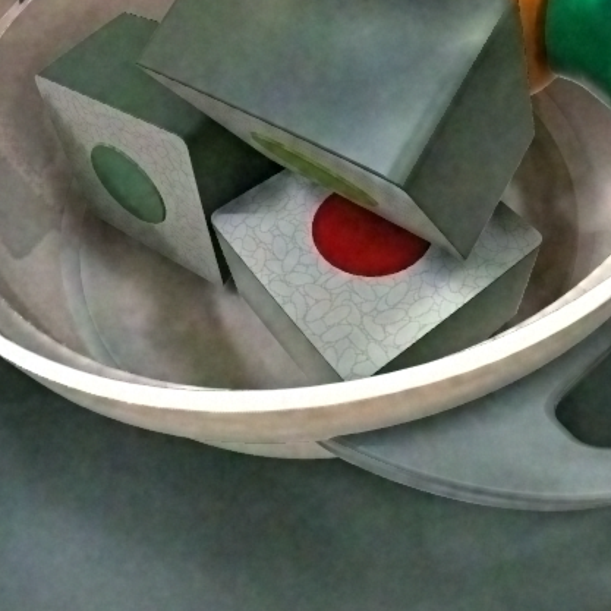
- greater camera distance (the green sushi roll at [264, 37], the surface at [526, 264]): surface at [526, 264]
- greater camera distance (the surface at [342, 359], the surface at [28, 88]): surface at [28, 88]
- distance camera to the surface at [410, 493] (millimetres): 92
